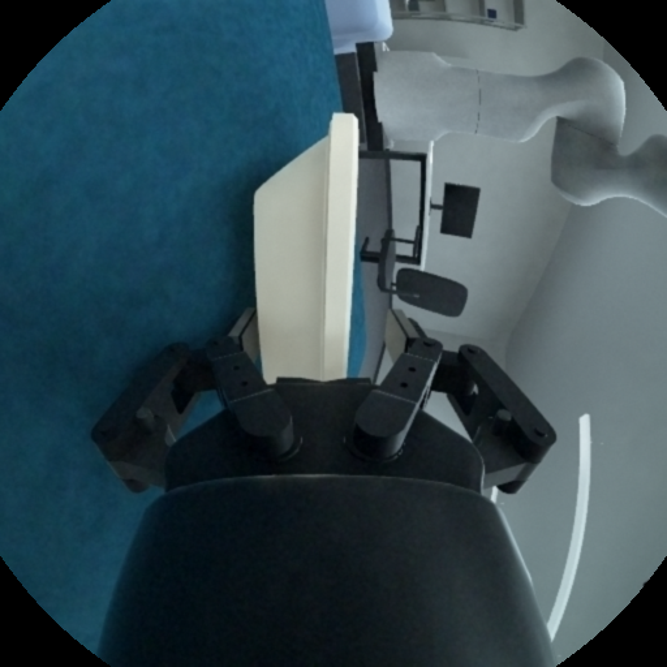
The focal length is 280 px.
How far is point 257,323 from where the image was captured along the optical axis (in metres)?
0.14

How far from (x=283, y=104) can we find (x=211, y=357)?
17.3cm

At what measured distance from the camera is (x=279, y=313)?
0.13 m

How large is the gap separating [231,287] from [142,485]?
0.11m

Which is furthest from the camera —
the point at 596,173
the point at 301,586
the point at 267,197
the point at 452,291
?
the point at 452,291

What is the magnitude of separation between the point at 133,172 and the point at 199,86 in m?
0.06

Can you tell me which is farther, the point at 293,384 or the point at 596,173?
the point at 596,173

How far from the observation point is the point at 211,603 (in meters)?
0.01

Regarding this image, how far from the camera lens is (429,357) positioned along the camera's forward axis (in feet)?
0.32

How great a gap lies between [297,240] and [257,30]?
15.0cm

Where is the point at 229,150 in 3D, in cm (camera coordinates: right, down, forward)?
(-5.4, -9.6, 11.6)

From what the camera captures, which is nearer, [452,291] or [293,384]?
[293,384]

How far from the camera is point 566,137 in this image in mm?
223

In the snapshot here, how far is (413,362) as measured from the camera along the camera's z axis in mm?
86

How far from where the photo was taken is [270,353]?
0.457 ft

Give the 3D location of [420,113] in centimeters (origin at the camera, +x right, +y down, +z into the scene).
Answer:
(11.8, -29.8, 27.9)

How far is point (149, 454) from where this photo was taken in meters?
0.06
